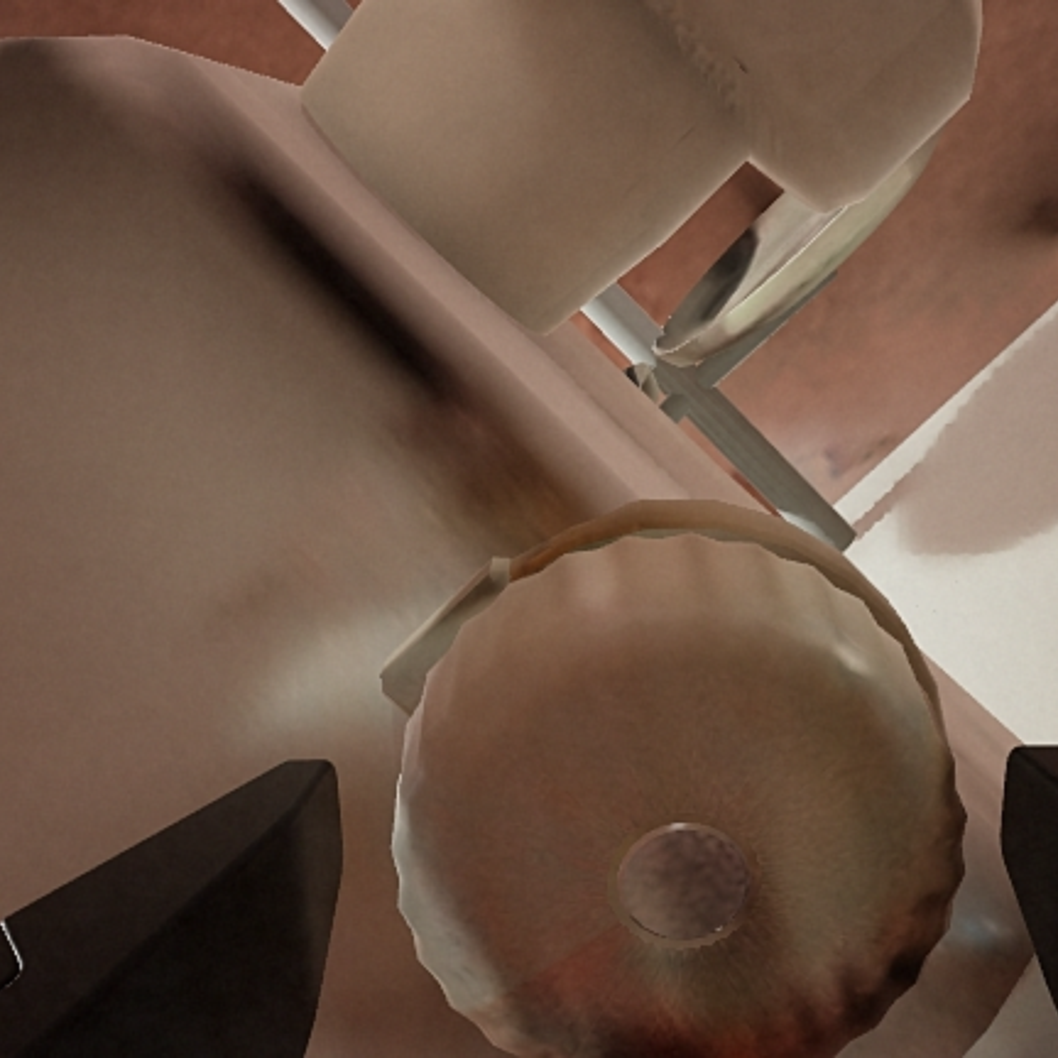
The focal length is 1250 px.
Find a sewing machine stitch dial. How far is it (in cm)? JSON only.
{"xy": [589, 836], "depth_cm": 9.6}
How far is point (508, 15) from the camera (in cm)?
12.4
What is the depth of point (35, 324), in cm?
10.9
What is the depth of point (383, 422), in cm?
10.9
